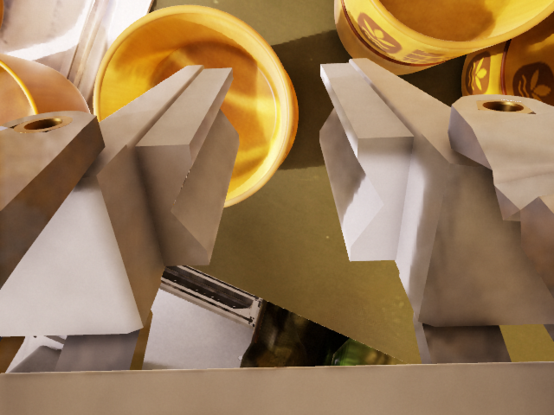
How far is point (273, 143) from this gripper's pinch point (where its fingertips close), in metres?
0.097

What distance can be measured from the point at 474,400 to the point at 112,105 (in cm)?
17.8

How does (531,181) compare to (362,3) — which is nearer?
(531,181)

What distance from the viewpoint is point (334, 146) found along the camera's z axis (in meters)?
0.090

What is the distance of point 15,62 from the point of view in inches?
8.54

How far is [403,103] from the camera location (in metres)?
0.062

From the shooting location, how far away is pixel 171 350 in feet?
2.224

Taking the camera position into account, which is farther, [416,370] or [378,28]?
[378,28]

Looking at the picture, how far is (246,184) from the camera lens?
178 mm

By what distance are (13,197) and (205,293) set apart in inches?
29.94

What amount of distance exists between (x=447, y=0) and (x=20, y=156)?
0.203m

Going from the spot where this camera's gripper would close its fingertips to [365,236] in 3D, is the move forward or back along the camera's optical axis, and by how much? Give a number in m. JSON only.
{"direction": "back", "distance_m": 0.044}

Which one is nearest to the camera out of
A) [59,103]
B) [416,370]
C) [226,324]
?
[416,370]

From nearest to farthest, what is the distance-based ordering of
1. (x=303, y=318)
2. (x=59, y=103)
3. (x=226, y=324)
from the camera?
1. (x=59, y=103)
2. (x=303, y=318)
3. (x=226, y=324)

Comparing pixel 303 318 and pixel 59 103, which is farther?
pixel 303 318

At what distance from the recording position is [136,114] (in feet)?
0.206

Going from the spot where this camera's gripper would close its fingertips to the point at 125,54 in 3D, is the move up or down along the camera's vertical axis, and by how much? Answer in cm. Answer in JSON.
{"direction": "up", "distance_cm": 3.7}

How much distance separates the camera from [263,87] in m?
0.199

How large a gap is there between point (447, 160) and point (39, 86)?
0.246 meters

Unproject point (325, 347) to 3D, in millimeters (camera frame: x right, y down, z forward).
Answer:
(74, 218, 592)

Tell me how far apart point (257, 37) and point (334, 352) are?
1.788 feet

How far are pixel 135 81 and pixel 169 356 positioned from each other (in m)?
0.609

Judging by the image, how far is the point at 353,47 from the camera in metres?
0.224

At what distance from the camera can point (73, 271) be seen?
1.86 inches

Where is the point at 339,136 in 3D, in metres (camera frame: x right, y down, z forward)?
(0.015, -0.017, 0.090)

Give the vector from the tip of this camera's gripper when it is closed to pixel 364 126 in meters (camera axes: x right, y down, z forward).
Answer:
(0.013, 0.015, -0.048)

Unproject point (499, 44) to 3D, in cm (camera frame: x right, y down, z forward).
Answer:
(11.7, -8.6, 20.1)
